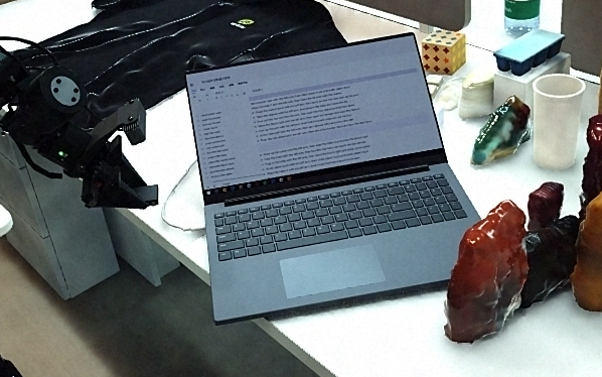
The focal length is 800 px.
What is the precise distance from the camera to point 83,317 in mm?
2104

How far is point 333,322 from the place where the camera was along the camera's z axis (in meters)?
0.927

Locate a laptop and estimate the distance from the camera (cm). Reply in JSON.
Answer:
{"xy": [286, 219], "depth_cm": 107.3}

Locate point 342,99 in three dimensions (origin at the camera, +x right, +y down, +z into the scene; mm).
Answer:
(60, -130, 1166)

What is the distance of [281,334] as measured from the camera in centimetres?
92.5

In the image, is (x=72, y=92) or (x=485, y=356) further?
(x=72, y=92)

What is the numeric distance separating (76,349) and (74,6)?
2.794 feet

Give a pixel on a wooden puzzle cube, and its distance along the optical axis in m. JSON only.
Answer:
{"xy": [452, 56], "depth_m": 1.367}

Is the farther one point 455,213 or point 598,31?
point 598,31

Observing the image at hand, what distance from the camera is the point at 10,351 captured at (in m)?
2.026

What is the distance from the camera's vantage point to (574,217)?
954 mm

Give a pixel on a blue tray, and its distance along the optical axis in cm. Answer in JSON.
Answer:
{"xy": [539, 49], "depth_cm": 119.4}

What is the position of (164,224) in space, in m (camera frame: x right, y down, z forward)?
(-0.191, 0.050, 1.118)

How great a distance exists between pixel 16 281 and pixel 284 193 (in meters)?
1.405

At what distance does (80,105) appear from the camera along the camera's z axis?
92.1 centimetres

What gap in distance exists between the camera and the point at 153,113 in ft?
4.580

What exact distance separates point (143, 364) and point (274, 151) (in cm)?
99.2

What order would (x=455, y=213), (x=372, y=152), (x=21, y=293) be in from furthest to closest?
(x=21, y=293)
(x=372, y=152)
(x=455, y=213)

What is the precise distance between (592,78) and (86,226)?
1.336 m

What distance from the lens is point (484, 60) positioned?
4.654ft
